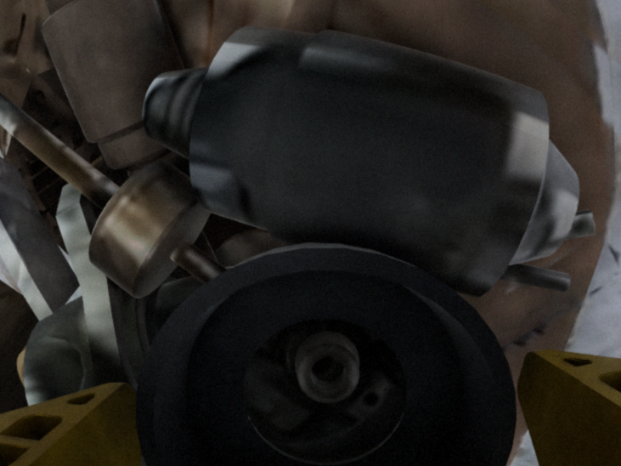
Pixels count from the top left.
The dark grey ring located at (456, 444) is at a depth of 8.8 centimetres.
In camera coordinates, the surface at (486, 359) has a depth of 7.0 centimetres.
The distance between the camera and the dark grey cylinder located at (405, 137) comes out to 6.9 centimetres.
The distance from the dark grey cylinder located at (405, 137) to the dark grey ring located at (456, 444) is 7.2 centimetres.
Relative to the camera, the surface at (18, 54) is deeper than the surface at (228, 190) by 4.5 centimetres.
Measured from the camera, the surface at (526, 242) is 7.8 centimetres away.
Of the surface at (189, 394) and the surface at (507, 317), the more distant from the viewpoint is the surface at (507, 317).
The surface at (400, 306) sits 9.1 centimetres from the camera.
